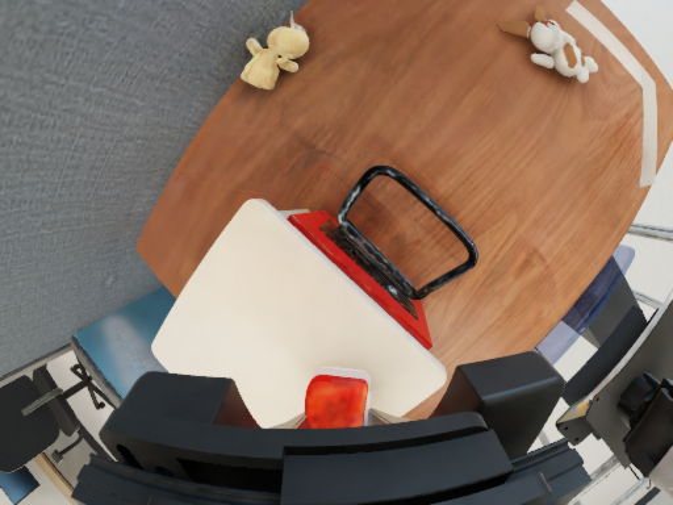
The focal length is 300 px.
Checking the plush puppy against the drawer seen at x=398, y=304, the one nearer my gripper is the drawer.
